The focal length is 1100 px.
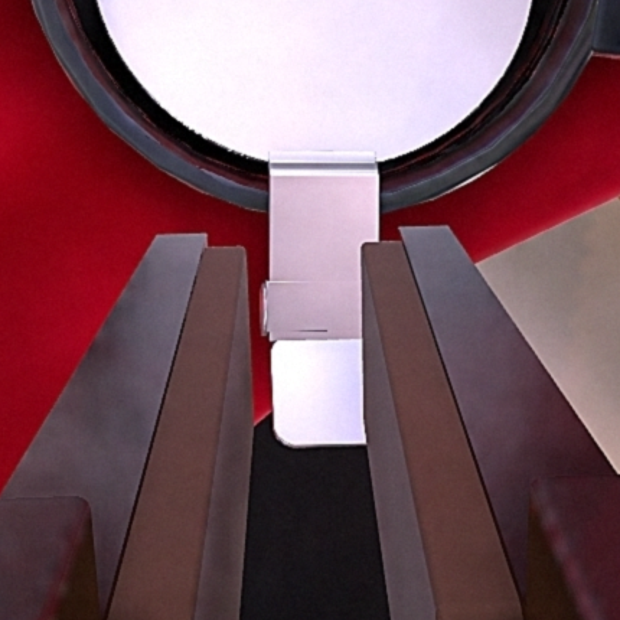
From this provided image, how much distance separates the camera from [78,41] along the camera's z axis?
0.434 feet

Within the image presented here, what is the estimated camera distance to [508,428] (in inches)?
2.02

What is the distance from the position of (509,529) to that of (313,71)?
98mm

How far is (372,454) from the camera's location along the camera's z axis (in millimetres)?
76

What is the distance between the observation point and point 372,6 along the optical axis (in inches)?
5.33

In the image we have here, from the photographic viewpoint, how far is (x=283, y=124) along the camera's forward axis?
0.133 meters

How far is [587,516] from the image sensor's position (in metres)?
0.035

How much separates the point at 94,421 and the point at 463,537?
1.9 centimetres

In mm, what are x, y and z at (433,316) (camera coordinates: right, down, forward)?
(7, 0, 65)

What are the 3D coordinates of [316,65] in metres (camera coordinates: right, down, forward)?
(0.001, -0.030, 0.134)

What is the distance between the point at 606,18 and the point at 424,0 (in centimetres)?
2.3

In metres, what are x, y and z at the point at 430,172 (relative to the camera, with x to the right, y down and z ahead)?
(0.015, -0.017, 0.137)

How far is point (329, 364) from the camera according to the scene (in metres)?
0.131

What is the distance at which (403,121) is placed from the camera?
0.440 feet

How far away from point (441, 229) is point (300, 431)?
0.050 metres

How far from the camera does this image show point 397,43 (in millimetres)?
135

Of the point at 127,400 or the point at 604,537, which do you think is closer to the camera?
the point at 604,537

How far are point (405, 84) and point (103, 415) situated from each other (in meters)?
0.090

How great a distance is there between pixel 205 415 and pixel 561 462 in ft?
0.057
